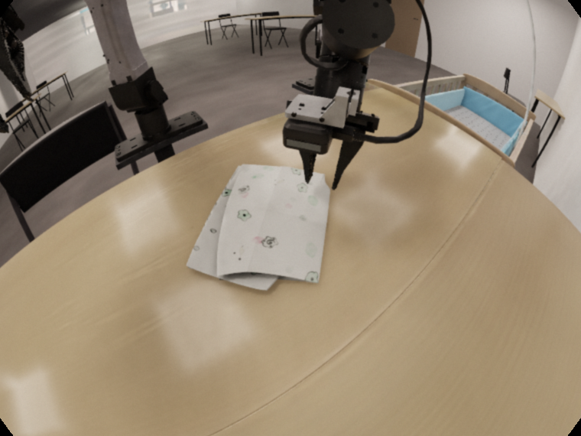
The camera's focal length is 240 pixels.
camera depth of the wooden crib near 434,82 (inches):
35.4
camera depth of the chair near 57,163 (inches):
17.0
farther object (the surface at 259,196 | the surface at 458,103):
surface at 458,103
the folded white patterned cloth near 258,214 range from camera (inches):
11.2
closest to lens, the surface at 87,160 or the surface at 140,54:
surface at 140,54
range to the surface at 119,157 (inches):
15.2
